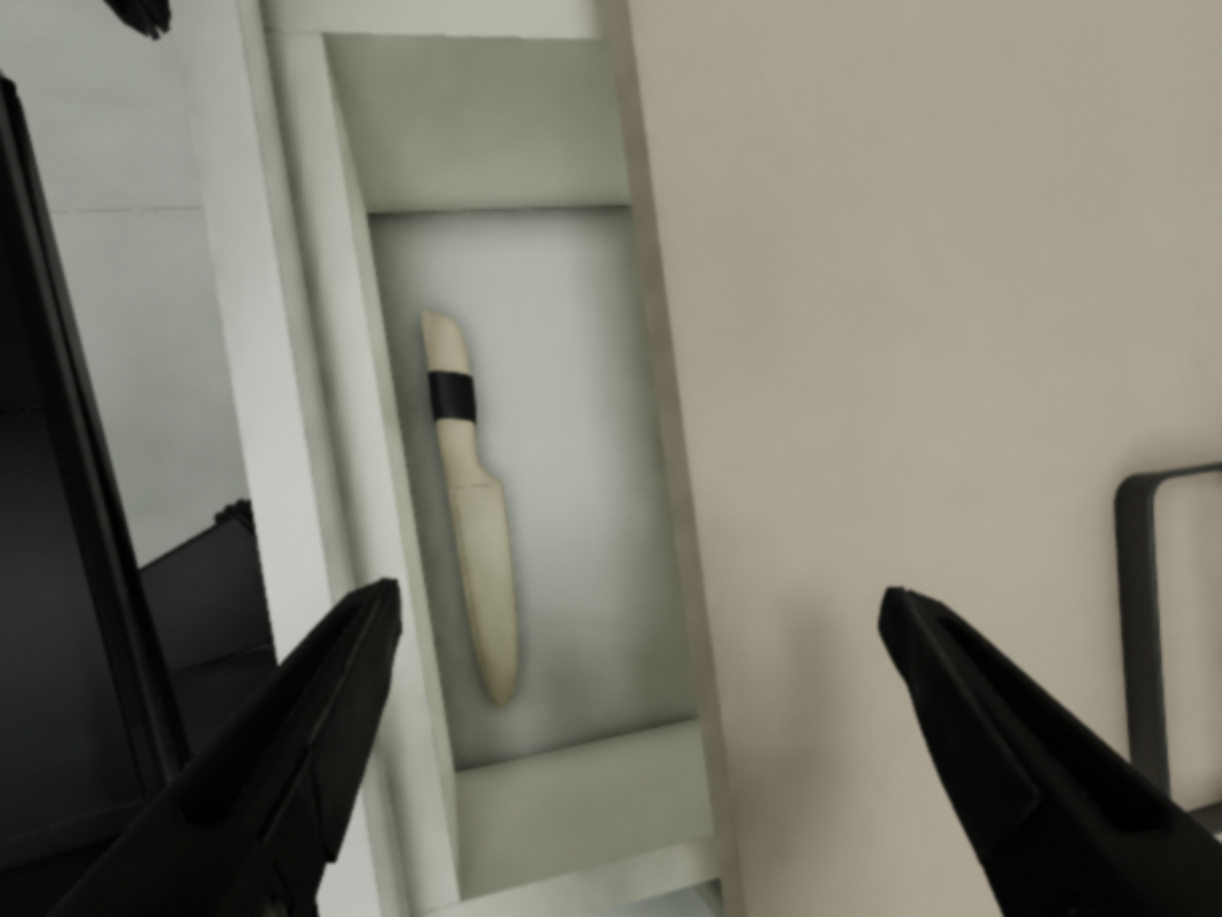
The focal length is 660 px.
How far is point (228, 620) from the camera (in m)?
0.619
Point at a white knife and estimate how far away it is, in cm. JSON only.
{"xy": [469, 501], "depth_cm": 33.9}
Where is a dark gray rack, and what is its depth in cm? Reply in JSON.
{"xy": [1138, 495], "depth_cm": 20.2}
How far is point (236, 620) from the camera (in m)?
0.621
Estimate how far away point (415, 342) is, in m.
0.338
